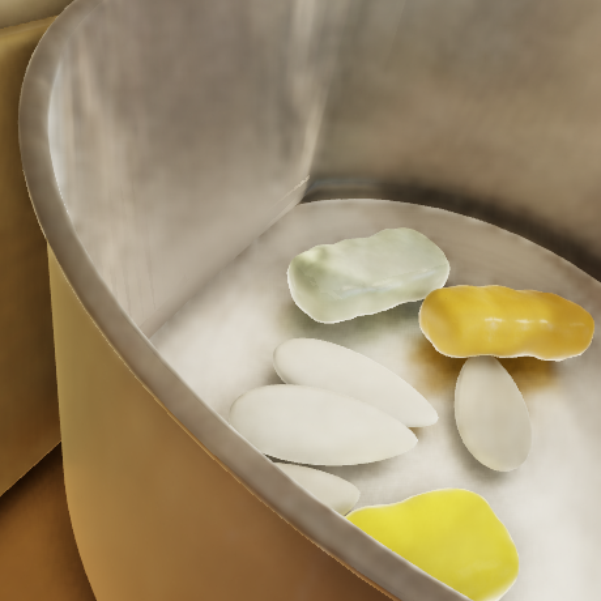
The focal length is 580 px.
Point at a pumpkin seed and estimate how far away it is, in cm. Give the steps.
Location: (322, 435)
Endpoints: (228, 412), (416, 443)
Size in pixels = √((416 − 228)² + (443 − 412)²) = 191 px
True size ≈ 2.1 cm
Depth = focal length × true size ÷ size in pixels = 580 × 2.1 ÷ 191 = 6.4 cm
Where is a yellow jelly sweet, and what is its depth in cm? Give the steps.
Location: (507, 323)
Endpoints: (419, 319), (594, 324)
Size in pixels = √((594 − 419)² + (324 − 319)²) = 175 px
True size ≈ 2.2 cm
Depth = focal length × true size ÷ size in pixels = 580 × 2.2 ÷ 175 = 7.3 cm
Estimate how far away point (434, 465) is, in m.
0.067
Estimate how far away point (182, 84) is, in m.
0.063
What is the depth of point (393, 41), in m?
0.085
